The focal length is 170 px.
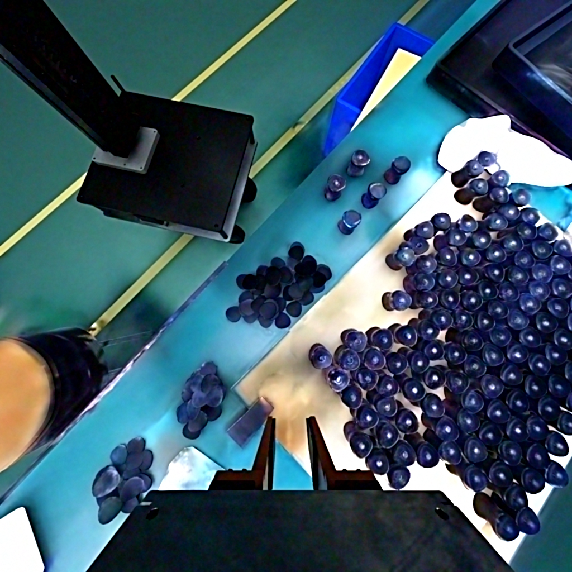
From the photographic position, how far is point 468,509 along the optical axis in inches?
7.28

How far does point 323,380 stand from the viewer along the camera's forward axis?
7.98 inches

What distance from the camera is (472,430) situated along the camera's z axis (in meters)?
0.177

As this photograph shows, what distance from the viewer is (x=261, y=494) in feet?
0.271

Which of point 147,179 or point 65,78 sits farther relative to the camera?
point 147,179

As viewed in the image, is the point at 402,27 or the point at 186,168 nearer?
the point at 186,168

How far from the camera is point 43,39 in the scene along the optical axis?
0.392m

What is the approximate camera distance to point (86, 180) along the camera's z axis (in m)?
0.615

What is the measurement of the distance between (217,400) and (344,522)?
0.152 meters

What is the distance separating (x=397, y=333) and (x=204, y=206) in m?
0.662

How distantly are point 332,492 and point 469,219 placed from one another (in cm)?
29.2

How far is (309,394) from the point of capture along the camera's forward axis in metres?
0.201

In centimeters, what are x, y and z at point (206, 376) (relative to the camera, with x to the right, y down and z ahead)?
(-9.1, 10.4, 20.0)

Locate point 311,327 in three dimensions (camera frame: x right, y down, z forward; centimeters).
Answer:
(3.1, 5.0, 21.1)

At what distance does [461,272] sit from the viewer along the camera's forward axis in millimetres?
199

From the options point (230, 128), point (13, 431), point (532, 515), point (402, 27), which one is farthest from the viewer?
point (402, 27)

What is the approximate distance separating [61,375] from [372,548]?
0.740m
